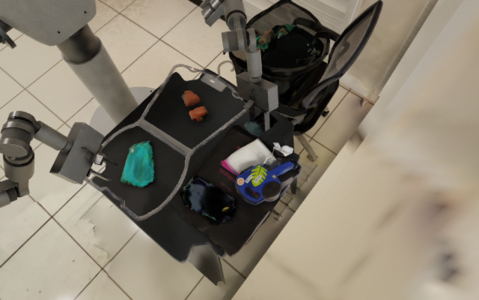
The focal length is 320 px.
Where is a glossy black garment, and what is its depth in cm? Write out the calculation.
Pixel: (221, 208)
Edge pixels: (184, 186), (233, 215)
Apparent span = √((233 - 184)² + (215 - 186)²) = 57 px
Physical span ≈ 20.9 cm
Depth = focal length × physical span / apparent span = 320 × 20.9 / 57 = 117.3 cm
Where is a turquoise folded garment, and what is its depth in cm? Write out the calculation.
Pixel: (141, 164)
Edge pixels: (137, 143), (137, 186)
Apparent span = 186 - 143 = 43 px
Physical span ≈ 17.4 cm
Depth = focal length × physical span / apparent span = 320 × 17.4 / 43 = 129.5 cm
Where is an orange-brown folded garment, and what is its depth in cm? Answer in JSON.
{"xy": [188, 100], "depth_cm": 131.7}
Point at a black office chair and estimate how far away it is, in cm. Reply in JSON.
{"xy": [342, 61], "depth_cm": 122.1}
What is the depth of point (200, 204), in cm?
113.9
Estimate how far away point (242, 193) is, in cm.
113.2
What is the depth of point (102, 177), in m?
1.023
